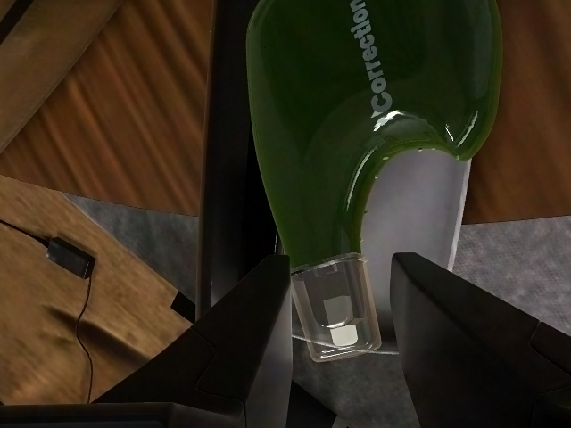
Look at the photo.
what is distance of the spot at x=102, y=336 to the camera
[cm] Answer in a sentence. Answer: The camera is 138.1 centimeters from the spot at x=102, y=336.
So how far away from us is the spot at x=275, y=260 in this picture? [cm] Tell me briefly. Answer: Roughly 10.1 centimeters.
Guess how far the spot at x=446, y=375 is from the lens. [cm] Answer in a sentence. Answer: I'd estimate 7.9 centimeters.
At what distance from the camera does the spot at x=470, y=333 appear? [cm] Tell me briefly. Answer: Around 7.1 centimeters.
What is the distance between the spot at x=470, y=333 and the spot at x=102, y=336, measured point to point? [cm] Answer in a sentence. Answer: My estimate is 141.4 centimeters.
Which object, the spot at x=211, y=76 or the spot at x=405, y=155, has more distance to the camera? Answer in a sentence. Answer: It's the spot at x=405, y=155.
